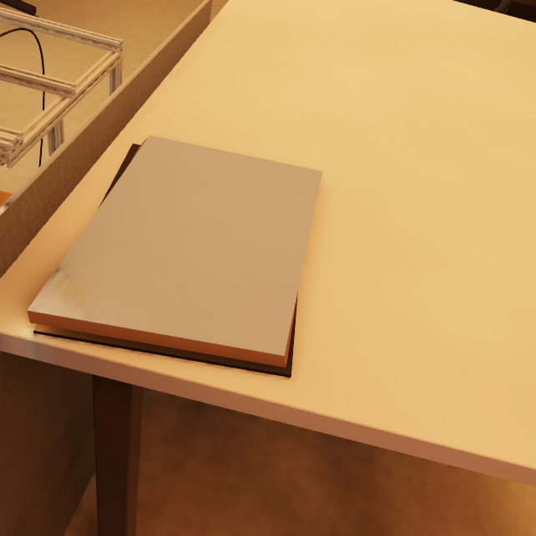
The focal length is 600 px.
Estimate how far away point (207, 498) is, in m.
1.135
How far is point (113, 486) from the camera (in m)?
0.708
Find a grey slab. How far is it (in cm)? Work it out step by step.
Location: (204, 291)
Edge pixels: (81, 232), (302, 270)
Size in the image = sqrt((302 - 81)**2 + (270 - 232)**2) = 224 px
True size ~ 21.1 cm
Depth = focal length * true size / size in the image = 600 * 21.1 / 224 = 56.5 cm
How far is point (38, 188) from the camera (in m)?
0.588
